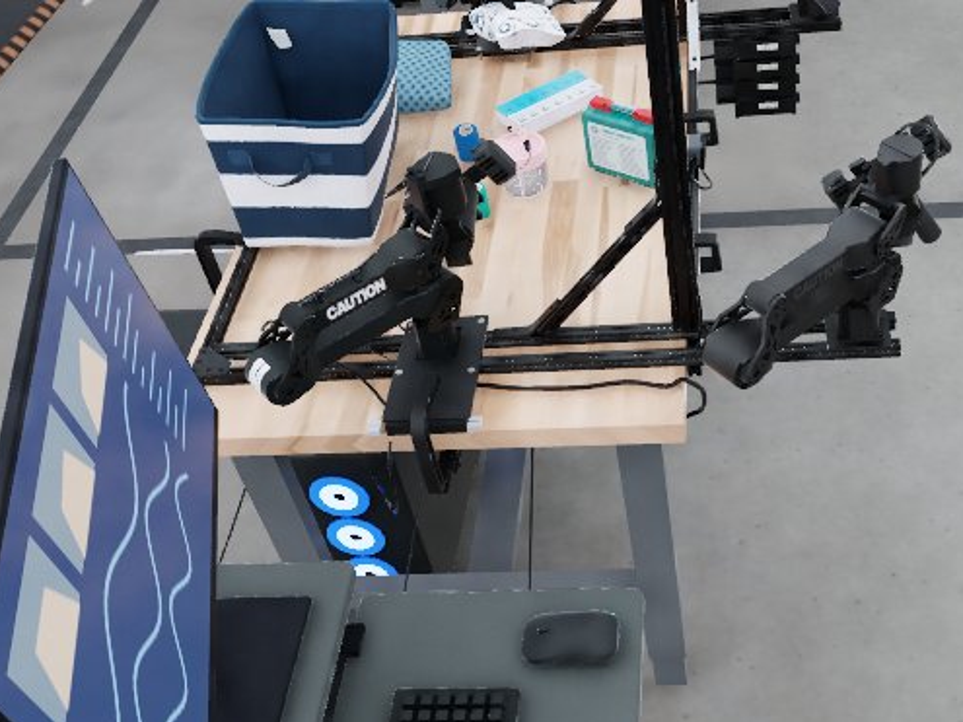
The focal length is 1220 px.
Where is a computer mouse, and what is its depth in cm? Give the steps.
Position in the image: (545, 645)
Opposite edges: (521, 638), (618, 634)
Apparent size = √((618 - 521)² + (638 - 634)²) = 97 px
Actual size ≈ 11.1 cm
Depth = focal length × actual size / apparent size = 1220 × 11.1 / 97 = 139.6 cm
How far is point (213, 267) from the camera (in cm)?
209.3
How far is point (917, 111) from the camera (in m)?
3.627
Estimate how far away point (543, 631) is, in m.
1.360
